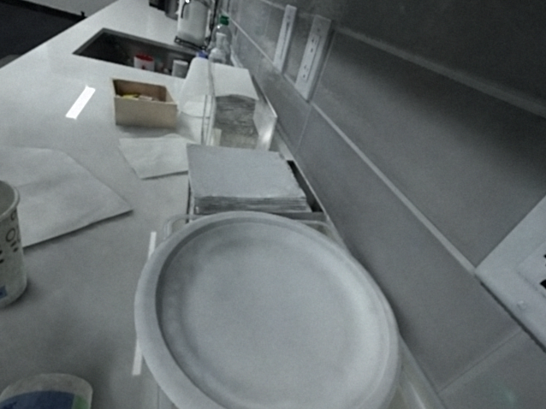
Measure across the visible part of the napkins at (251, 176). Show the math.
Actual size ≈ 14.1 cm
Edge pixels: (189, 174), (295, 179)
Size in pixels = √((295 − 189)² + (179 − 174)²) = 106 px
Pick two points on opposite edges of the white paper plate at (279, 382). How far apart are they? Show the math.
Actual size ≈ 20.7 cm
Edge pixels: (142, 271), (392, 396)
Size in pixels = √((392 − 142)² + (396 − 271)²) = 280 px
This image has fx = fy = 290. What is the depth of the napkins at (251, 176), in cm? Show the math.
Distance = focal length × actual size / size in pixels = 290 × 14.1 / 106 = 38.6 cm
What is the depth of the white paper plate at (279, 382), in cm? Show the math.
Distance = focal length × actual size / size in pixels = 290 × 20.7 / 280 = 21.4 cm
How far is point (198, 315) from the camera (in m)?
0.232
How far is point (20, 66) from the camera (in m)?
0.760
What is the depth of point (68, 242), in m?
0.377
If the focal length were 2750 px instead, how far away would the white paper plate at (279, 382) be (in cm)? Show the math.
Distance = focal length × actual size / size in pixels = 2750 × 20.7 / 280 = 203.3 cm
